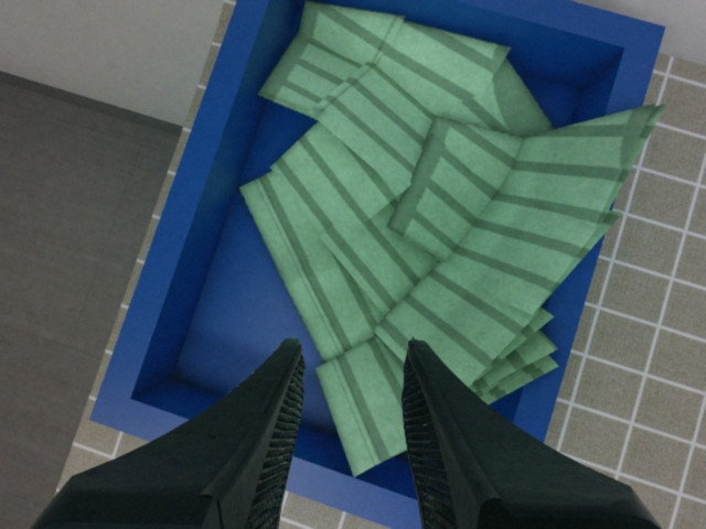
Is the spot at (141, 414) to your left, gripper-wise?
yes
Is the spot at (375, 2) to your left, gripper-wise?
no
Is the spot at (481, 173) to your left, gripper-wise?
no
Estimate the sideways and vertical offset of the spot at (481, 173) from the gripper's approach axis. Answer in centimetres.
It's 9.5 cm to the right and 3.1 cm up.
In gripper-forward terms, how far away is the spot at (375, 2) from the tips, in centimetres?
About 24.3 cm along the axis.
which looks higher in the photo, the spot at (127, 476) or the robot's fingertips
The robot's fingertips are higher in the photo.
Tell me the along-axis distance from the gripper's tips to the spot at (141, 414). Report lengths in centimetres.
About 10.4 cm.
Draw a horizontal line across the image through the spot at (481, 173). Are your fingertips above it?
No.
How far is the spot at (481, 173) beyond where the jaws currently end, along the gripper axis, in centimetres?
It's 20.6 cm.
